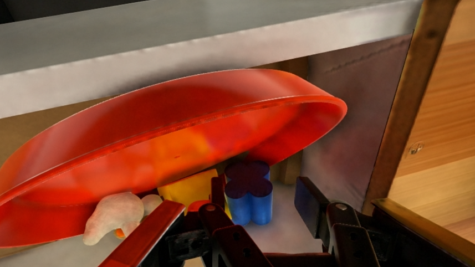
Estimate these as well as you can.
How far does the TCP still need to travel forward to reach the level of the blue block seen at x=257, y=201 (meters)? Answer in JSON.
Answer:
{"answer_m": 0.015}
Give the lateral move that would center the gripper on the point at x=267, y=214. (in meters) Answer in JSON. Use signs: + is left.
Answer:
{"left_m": -0.012}
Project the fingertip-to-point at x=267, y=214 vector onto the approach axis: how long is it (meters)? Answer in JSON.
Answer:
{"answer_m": 0.023}
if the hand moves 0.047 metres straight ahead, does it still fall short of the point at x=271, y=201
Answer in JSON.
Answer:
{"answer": false}
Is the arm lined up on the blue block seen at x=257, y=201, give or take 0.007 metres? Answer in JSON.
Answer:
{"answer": false}
